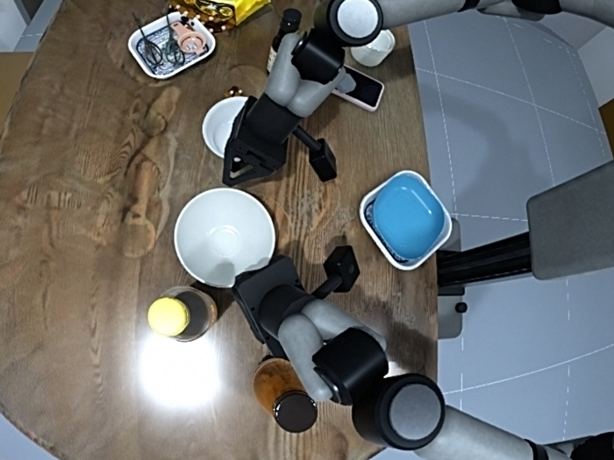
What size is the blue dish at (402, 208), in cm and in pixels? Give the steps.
Physical size ~ 13.0 cm
Edges: (381, 191), (434, 243)
Size in the image = sqrt((434 - 381)**2 + (243 - 191)**2) = 74 px
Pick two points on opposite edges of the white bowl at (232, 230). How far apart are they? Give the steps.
Physical size ~ 14.4 cm
Edges: (180, 262), (265, 209)
Size in the image = sqrt((265 - 180)**2 + (262 - 209)**2) = 100 px
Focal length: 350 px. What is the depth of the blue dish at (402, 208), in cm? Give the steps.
Depth = focal length * physical size / size in the image = 350 * 13.0 / 74 = 61.5 cm
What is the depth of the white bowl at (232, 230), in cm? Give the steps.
Depth = focal length * physical size / size in the image = 350 * 14.4 / 100 = 50.4 cm
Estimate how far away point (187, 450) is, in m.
0.427
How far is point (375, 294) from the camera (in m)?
0.573
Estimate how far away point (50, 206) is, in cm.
47.4
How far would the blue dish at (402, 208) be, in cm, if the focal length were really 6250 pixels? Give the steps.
Depth = focal length * physical size / size in the image = 6250 * 13.0 / 74 = 1098.0 cm
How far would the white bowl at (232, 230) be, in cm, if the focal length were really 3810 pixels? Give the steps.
Depth = focal length * physical size / size in the image = 3810 * 14.4 / 100 = 548.6 cm
